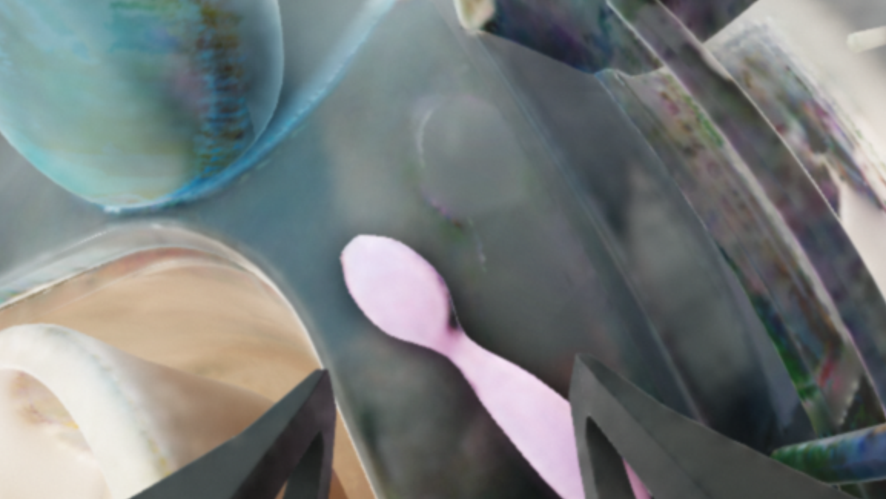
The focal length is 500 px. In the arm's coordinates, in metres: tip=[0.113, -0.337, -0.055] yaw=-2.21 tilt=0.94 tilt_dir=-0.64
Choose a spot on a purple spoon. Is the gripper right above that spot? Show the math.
Purple spoon: at (423, 295)
Going straight down, the gripper lands at: (450, 401)
Error right in the image ≈ -0.007 m
Error up in the image ≈ 0.031 m
Image right, in the arm's axes = (cos(yaw), sin(yaw)) = (cos(-2.21), sin(-2.21)) = (-0.597, -0.803)
Image up, in the arm's axes = (-sin(yaw), cos(yaw)) = (0.803, -0.597)
Move = error right × image right + error up × image up = -0.007 × (-0.597, -0.803) + 0.031 × (0.803, -0.597) = (0.029, -0.013) m
New position = tip + move = (0.113, -0.337) + (0.029, -0.013) = (0.142, -0.350) m
Length of the move = √(0.029² + (-0.013)²) = 0.032 m
Lined up (within 0.02 m)? 0.032 ≥ 0.02, so no
